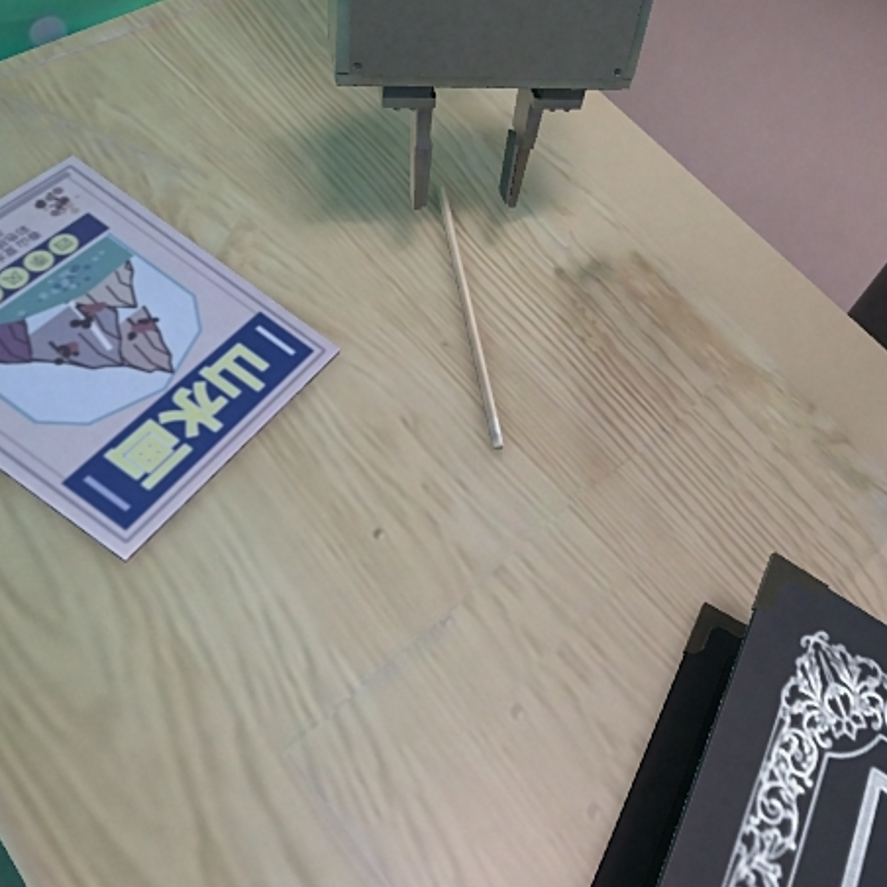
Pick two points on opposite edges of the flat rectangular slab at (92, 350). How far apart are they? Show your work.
True size ≈ 16.0 cm
Edge pixels: (3, 472), (180, 232)
Apparent size = √((180 − 3)² + (472 − 232)²) = 298 px
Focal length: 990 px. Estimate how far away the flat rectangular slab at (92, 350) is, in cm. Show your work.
Depth = focal length × true size / apparent size = 990 × 16.0 / 298 = 53.2 cm
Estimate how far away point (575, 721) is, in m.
0.458
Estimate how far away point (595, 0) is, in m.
0.474
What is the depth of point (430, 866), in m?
0.413
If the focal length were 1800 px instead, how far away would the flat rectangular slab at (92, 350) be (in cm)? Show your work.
Depth = focal length × true size / apparent size = 1800 × 16.0 / 298 = 96.6 cm
